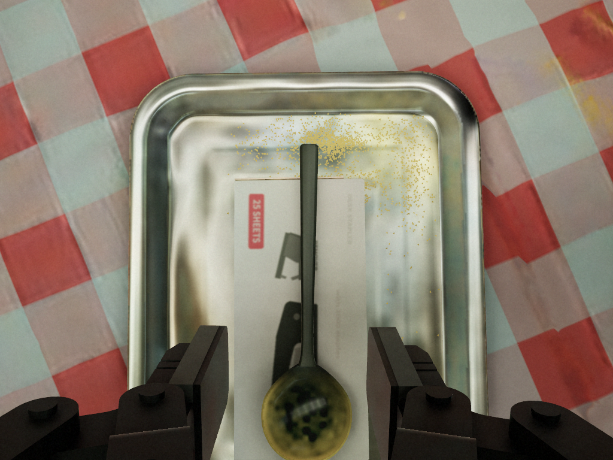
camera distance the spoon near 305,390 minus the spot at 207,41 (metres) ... -0.068
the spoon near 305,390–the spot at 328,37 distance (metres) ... 0.189
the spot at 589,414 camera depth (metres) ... 0.313
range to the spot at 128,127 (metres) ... 0.321
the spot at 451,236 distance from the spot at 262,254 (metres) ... 0.109
